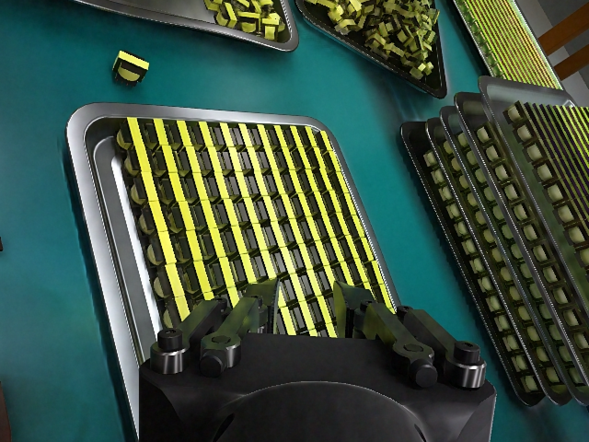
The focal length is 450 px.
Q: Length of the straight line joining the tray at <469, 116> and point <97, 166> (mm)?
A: Straight line: 441 millimetres.
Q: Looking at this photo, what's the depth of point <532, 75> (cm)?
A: It's 91.0 centimetres away.
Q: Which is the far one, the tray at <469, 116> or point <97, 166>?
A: I think the tray at <469, 116>.
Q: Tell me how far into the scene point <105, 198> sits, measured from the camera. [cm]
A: I'd estimate 33.6 centimetres.
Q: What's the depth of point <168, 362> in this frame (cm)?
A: It's 11.2 centimetres away.
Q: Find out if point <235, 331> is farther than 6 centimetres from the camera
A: Yep
